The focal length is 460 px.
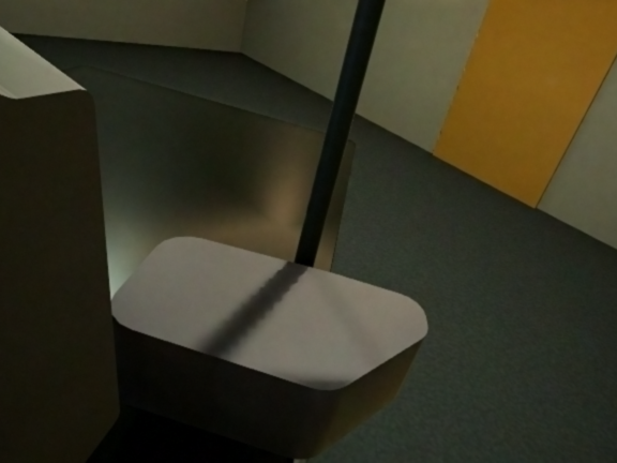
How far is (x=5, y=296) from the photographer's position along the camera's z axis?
152 millimetres

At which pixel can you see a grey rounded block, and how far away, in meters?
(324, 341), 0.287 meters

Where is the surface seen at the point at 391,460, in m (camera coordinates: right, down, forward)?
(0.217, 0.597, 1.183)

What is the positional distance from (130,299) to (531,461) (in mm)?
1380

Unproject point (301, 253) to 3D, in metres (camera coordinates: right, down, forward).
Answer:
(-0.005, 0.017, 0.357)

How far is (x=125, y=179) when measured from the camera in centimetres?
61.0

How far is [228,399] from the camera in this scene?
27.1 centimetres

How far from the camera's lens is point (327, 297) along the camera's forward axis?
1.069ft

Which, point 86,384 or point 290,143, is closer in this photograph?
point 86,384

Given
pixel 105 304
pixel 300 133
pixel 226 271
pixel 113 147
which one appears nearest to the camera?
pixel 105 304

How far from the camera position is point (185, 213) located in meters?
0.57

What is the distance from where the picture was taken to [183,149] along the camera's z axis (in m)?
0.73

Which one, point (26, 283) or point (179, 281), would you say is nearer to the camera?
point (26, 283)

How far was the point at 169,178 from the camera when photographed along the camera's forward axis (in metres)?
0.64

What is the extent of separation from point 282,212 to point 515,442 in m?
1.14

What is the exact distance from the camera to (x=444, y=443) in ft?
4.14

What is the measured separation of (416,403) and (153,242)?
3.654 ft

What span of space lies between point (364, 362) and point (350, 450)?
3.387 ft
